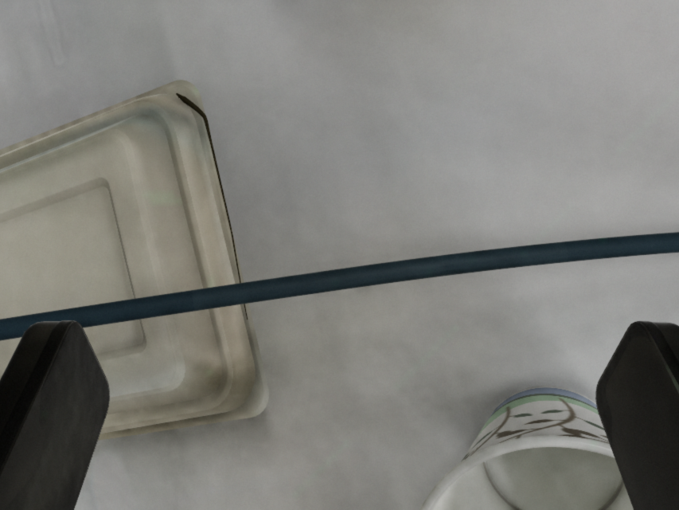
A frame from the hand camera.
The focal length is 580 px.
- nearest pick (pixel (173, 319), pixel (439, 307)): Pixel (173, 319).
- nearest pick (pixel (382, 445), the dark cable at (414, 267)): The dark cable at (414, 267).
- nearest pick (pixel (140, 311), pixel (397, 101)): Pixel (140, 311).
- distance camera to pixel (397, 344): 29 centimeters.
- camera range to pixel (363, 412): 29 centimeters.
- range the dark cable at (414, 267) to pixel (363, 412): 12 centimeters.
